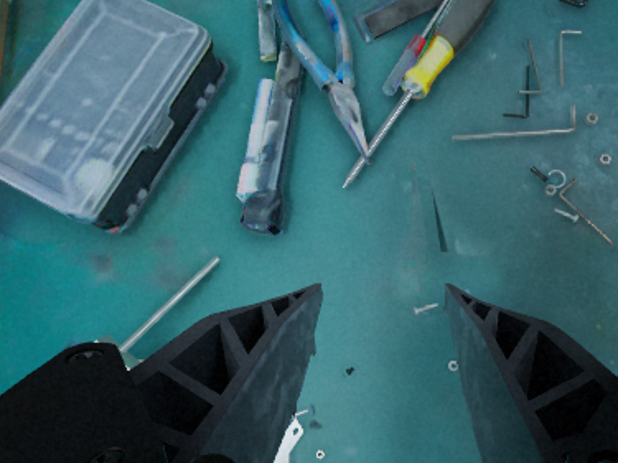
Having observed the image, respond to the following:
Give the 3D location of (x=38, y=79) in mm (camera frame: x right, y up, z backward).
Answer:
(-171, 98, -328)

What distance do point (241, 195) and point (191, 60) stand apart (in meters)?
0.10

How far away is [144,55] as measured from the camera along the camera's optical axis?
12.52 inches

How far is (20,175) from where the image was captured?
0.31m

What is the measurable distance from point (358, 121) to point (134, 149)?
0.503 ft

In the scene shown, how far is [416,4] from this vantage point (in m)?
0.34

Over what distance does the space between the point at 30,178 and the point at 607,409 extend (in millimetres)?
338

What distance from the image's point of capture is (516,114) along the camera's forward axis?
0.995 ft

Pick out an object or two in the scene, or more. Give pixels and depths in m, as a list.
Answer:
- clear lidded parts box (91, 139): 0.307 m
- blue handled needle nose pliers (341, 102): 0.316 m

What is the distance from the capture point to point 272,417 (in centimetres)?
7.8

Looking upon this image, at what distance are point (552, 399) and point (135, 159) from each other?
0.999 ft

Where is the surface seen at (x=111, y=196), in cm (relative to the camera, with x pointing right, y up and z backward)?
(-12.3, 2.0, -30.7)

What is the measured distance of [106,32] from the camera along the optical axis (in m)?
0.33

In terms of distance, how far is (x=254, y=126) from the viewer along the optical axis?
0.33 m

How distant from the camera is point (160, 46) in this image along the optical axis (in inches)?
12.50
